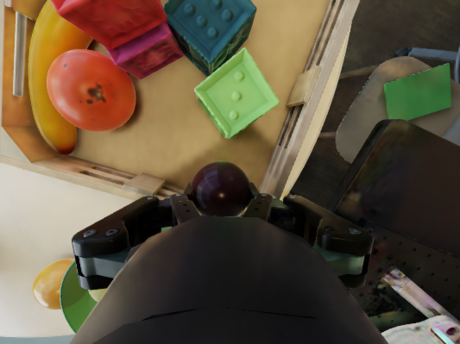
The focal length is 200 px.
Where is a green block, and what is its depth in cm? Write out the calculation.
Position in the image: (226, 104)
Opposite edges: (218, 69), (255, 120)
Apparent span = sqrt((255 - 218)^2 + (120 - 69)^2) = 63 px
Real span: about 5.3 cm
Depth = focal length * real span / apparent span = 200 * 5.3 / 63 = 16.8 cm
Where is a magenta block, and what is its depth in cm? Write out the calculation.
Position in the image: (148, 54)
Opposite edges: (116, 66), (174, 37)
Apparent span = sqrt((174 - 116)^2 + (66 - 37)^2) = 65 px
Real span: about 5.4 cm
Depth = focal length * real span / apparent span = 200 * 5.4 / 65 = 16.6 cm
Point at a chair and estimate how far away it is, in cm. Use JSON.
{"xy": [372, 90], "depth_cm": 80.5}
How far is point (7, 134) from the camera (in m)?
0.19
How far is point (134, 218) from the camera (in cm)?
11.7
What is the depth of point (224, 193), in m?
0.16
